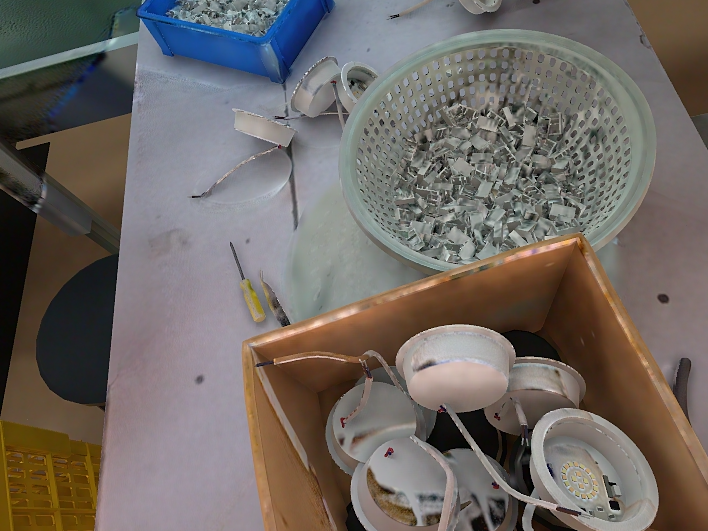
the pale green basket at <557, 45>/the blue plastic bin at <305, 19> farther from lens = The blue plastic bin
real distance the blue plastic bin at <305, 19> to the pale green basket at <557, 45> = 0.320m
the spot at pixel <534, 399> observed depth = 0.332m
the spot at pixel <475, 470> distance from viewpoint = 0.362m
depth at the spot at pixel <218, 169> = 0.606m
